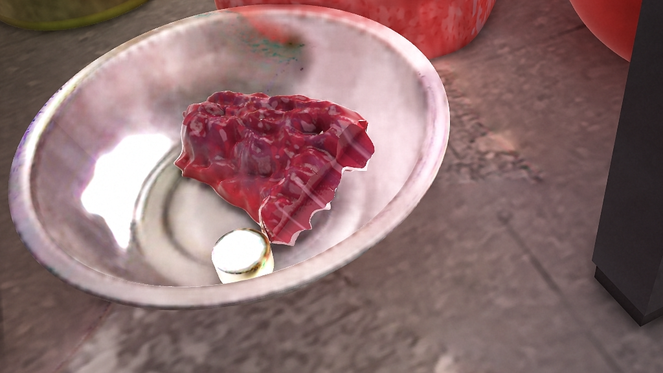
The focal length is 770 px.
Am I right that the spot at column 241, row 68 is closer to the camera than the spot at column 280, row 239, or not? (yes/no)
Answer: no
distance from camera to the dark red crinkled slab at pixel column 224, row 142?
Answer: around 26.3 inches
The dark red crinkled slab at pixel column 224, row 142 is how far from the spot at column 280, row 239?
Answer: around 4.4 inches
